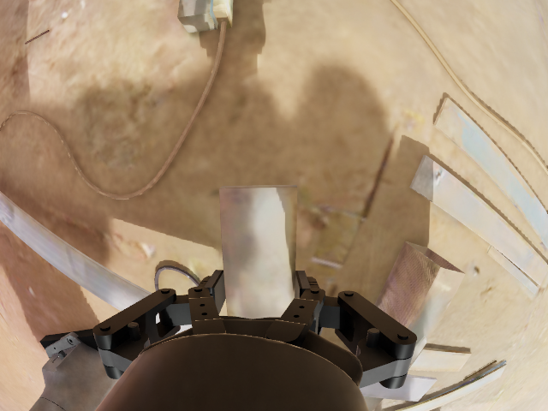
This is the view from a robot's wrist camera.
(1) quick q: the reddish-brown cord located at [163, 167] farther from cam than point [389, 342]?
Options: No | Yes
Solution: Yes
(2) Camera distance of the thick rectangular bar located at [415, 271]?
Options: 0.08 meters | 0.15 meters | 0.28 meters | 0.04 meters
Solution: 0.28 meters
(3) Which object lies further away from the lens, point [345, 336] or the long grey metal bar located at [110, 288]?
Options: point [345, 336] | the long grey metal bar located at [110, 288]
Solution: the long grey metal bar located at [110, 288]
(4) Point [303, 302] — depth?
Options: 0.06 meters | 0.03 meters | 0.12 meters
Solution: 0.12 meters
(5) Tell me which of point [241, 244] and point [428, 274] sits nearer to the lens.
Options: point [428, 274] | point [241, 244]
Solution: point [241, 244]
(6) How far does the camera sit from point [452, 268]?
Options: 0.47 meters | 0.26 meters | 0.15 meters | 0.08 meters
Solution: 0.26 meters
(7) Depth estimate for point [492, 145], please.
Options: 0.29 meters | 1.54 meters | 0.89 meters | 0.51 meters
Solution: 0.29 meters
